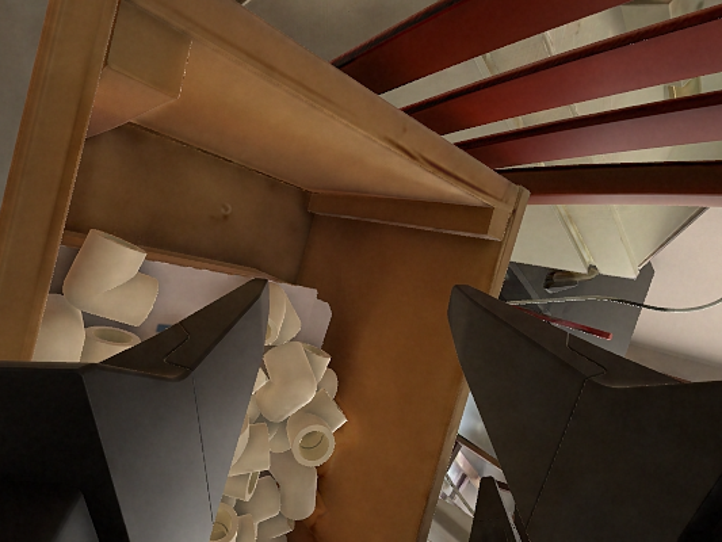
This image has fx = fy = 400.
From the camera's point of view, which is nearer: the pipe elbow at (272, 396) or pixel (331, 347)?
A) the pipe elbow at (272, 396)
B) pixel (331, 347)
A
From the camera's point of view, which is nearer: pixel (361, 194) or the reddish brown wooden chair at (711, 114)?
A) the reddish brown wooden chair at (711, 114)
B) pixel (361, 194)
A
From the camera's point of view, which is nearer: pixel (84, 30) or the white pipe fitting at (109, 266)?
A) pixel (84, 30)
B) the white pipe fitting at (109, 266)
A
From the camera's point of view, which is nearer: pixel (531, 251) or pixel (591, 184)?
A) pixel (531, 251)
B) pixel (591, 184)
B
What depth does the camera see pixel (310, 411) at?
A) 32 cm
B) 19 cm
A
